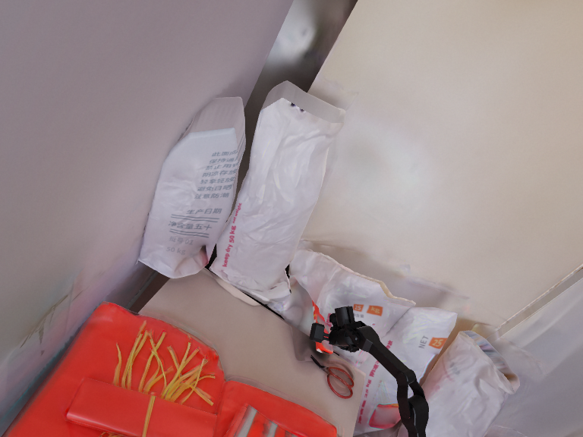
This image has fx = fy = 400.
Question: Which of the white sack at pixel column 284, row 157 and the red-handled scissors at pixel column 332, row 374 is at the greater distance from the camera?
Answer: red-handled scissors

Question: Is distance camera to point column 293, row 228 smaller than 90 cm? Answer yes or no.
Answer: No.

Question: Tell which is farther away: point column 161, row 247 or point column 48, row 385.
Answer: point column 161, row 247

